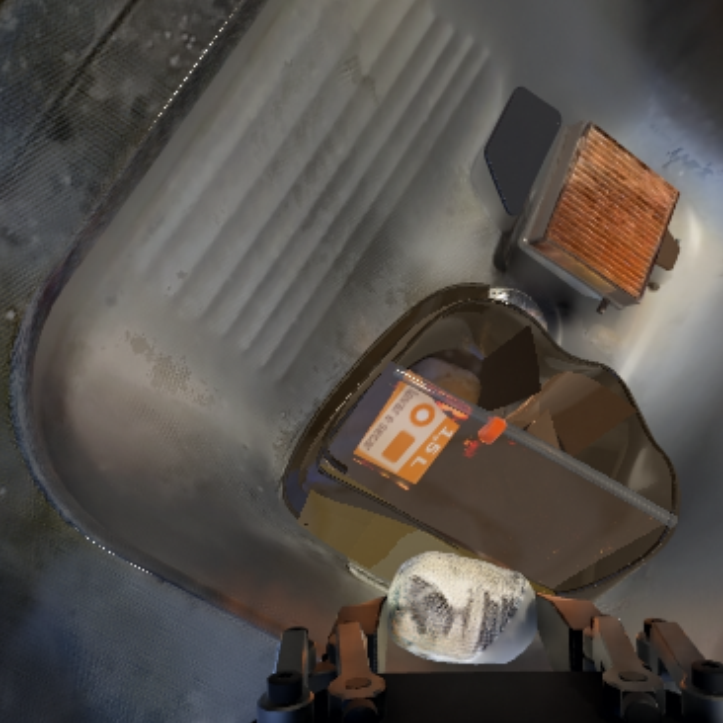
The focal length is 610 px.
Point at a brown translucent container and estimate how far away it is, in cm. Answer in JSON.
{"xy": [579, 467], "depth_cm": 35.5}
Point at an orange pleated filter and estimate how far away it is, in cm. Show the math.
Location: (623, 210)
Edge pixels: (491, 131), (654, 264)
Apparent span = sqrt((654 - 491)**2 + (264 - 131)**2) = 210 px
True span ~ 17.0 cm
Depth = focal length * true span / apparent span = 610 * 17.0 / 210 = 49.4 cm
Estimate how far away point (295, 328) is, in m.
0.42
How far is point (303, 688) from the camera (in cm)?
11.0
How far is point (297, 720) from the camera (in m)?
0.10
